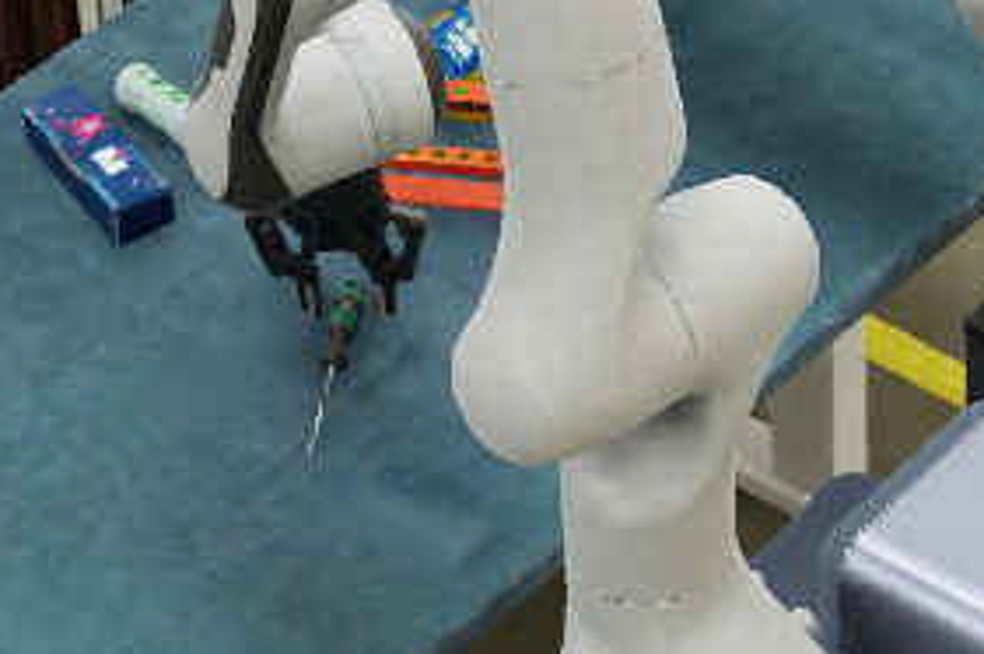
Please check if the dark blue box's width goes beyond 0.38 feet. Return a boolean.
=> false
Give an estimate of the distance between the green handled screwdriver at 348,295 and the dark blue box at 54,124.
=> 1.0 feet
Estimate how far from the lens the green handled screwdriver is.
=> 9.7 feet
